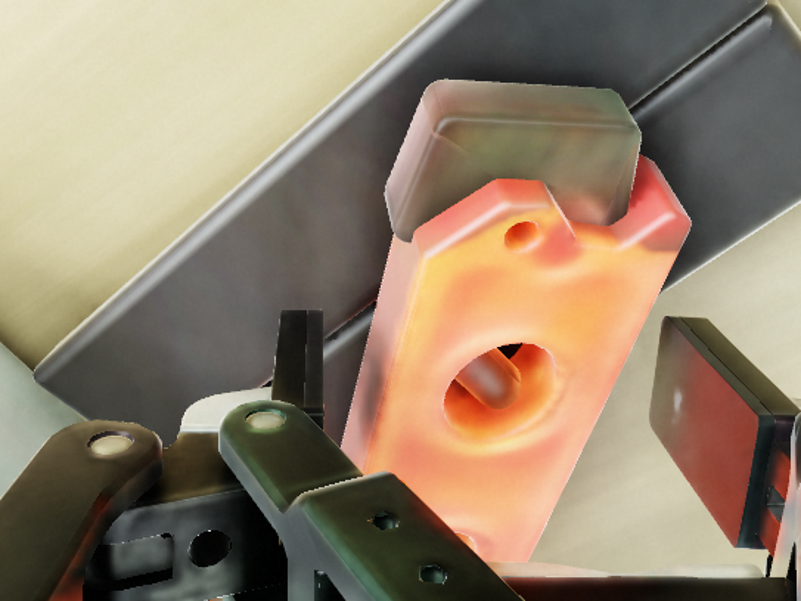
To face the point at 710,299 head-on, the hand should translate 5 cm right and 0 cm up.
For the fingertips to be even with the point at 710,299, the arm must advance 2 cm.
